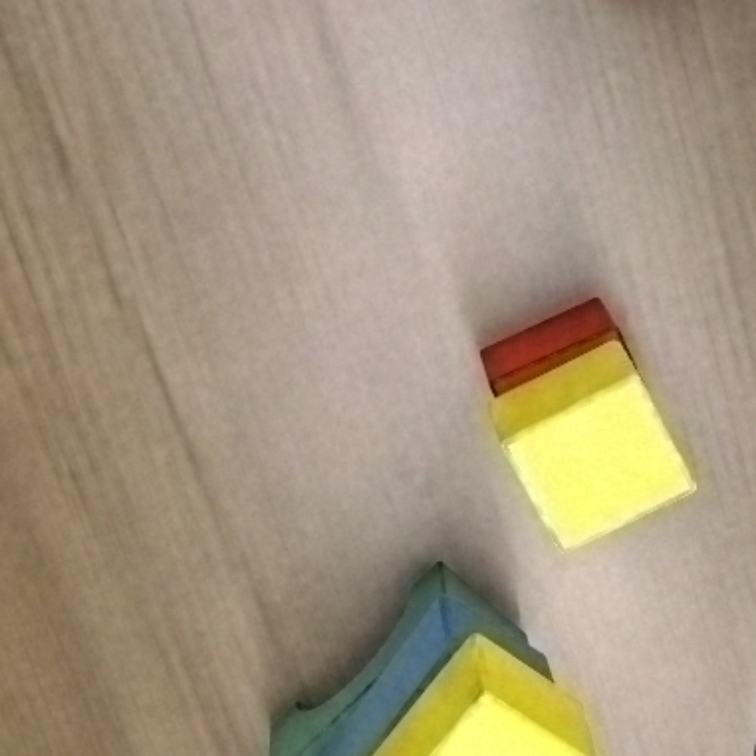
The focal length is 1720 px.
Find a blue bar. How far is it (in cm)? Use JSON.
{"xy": [437, 651], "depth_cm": 36.3}
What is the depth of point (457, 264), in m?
0.393
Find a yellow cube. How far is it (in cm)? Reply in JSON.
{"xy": [562, 445], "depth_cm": 34.4}
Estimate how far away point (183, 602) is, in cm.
41.9
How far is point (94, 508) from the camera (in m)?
0.412
